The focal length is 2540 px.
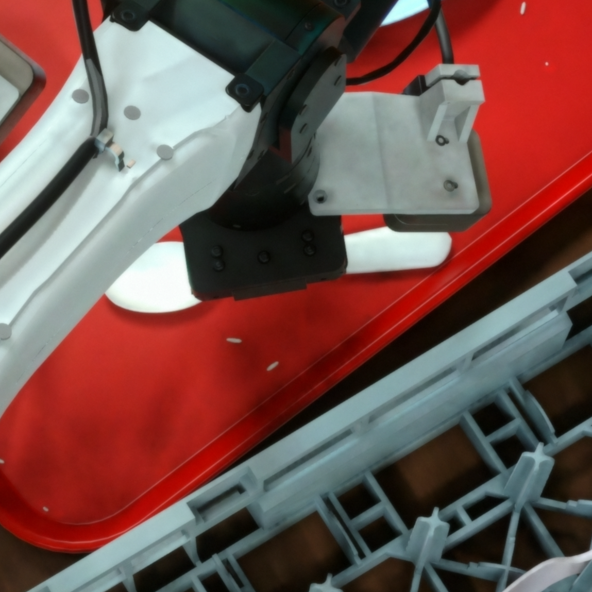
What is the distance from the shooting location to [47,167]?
827 millimetres

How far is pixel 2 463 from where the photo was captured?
1.144 meters

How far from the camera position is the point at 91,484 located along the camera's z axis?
1.142 metres

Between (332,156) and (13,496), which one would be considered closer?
(332,156)

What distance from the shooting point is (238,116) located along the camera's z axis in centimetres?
85.8

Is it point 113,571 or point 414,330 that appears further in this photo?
point 414,330

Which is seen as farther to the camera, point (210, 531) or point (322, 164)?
point (210, 531)

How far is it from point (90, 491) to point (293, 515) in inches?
3.66

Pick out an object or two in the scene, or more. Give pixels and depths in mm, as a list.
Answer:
- gray dishwasher rack [364,435]: 1091 mm

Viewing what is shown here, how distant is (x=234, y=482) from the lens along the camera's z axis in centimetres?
106.8

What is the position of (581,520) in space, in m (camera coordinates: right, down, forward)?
(0.129, 0.101, 1.146)

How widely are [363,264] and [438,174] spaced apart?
117mm

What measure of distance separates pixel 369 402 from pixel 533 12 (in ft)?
0.829

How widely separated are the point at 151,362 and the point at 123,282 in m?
0.040

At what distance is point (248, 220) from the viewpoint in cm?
103.8

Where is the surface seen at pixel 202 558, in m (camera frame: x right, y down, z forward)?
(-0.042, 0.118, 1.138)

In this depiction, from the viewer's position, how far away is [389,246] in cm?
116.9

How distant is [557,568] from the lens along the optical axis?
3.608 feet
